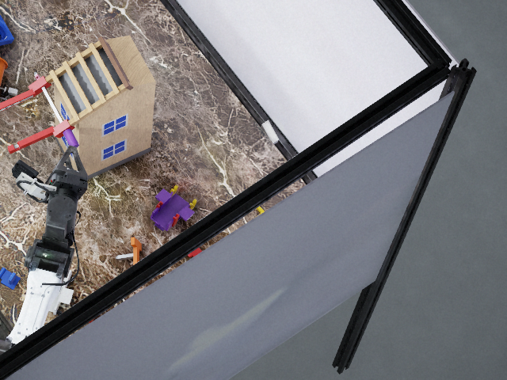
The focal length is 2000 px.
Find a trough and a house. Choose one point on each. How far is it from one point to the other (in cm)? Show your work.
Trough: at (178, 207), depth: about 430.2 cm
House: at (120, 92), depth: about 397.5 cm
Difference in the image plane: about 25.3 cm
Depth difference = 430.2 - 397.5 = 32.7 cm
Straight-line distance = sqrt(difference in the image plane^2 + depth difference^2) = sqrt(25.3^2 + 32.7^2) = 41.3 cm
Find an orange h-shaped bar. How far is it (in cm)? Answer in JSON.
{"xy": [134, 241], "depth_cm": 423.4}
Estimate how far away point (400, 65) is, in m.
3.65
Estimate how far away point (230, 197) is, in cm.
433.3
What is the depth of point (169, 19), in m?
4.48
